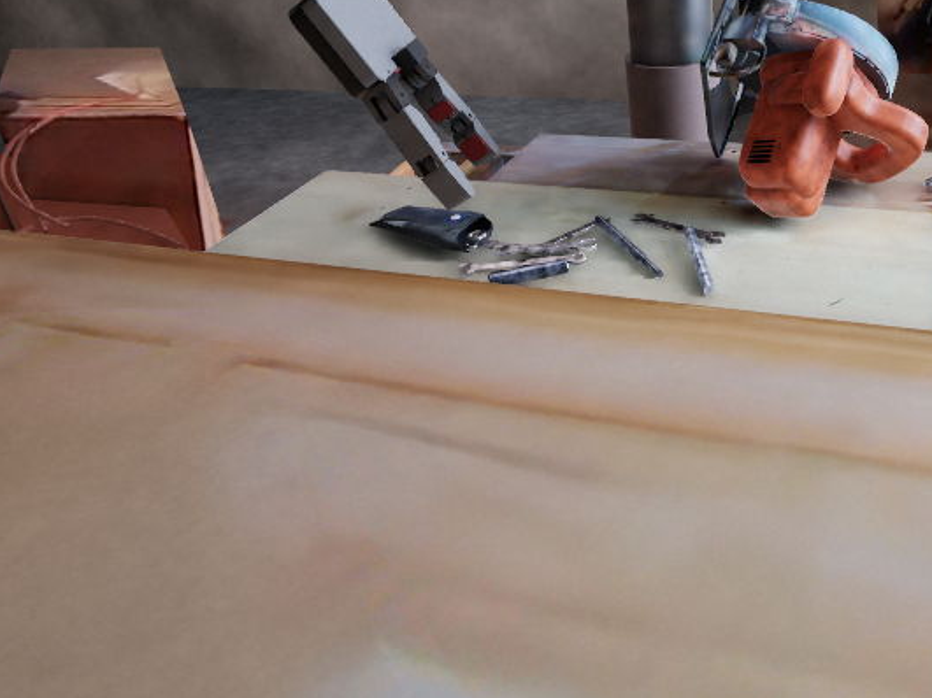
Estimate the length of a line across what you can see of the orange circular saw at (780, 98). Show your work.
Real span ≈ 27.6 cm
Edges: (702, 58), (909, 166)
Span in pixels = sqrt((909 - 702)^2 + (166 - 58)^2) = 233 px
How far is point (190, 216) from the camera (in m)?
2.600
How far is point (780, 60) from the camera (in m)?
1.053
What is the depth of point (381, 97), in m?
1.002
